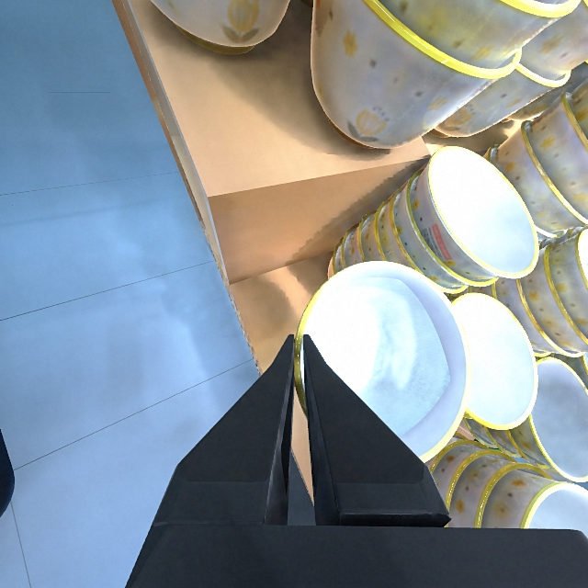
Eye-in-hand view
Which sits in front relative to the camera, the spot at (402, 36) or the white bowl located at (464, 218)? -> spot at (402, 36)
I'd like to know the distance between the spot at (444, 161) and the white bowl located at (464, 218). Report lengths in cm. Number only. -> 7.1
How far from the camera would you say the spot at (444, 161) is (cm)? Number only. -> 16.8
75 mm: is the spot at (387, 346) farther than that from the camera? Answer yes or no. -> Yes
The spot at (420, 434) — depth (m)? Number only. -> 0.120
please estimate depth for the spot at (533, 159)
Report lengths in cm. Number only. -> 16.3
